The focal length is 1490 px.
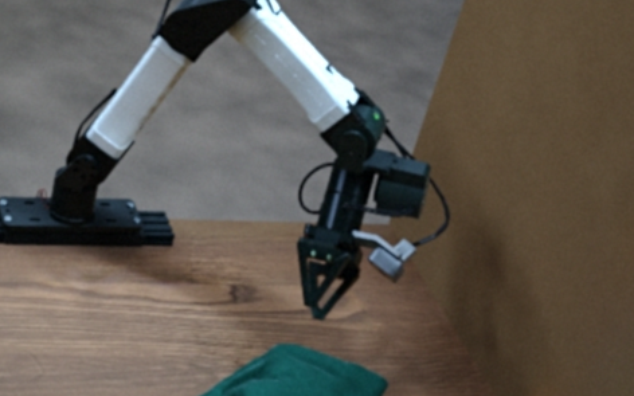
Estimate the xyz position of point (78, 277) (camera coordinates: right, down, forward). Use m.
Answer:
(-0.327, 0.109, 2.037)

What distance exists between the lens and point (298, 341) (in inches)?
80.46

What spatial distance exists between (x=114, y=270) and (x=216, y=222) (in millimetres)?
222

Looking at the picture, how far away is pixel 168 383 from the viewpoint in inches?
74.82

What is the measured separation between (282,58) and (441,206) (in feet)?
1.450

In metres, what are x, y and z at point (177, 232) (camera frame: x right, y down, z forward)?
(-0.204, 0.051, 2.187)

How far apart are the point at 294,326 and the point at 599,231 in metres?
0.460

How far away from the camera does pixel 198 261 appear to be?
7.024 feet

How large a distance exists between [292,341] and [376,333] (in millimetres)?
135

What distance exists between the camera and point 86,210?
206.7cm

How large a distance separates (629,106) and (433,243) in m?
0.508

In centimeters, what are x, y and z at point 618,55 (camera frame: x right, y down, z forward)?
(36.2, -17.1, 181.3)

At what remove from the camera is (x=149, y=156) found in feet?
12.357

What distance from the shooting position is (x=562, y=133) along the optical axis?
192.0 centimetres

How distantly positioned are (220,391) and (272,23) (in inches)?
18.11

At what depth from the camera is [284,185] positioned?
150.07 inches

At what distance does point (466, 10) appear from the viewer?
2.148 meters

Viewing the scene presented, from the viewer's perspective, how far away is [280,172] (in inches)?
152.05
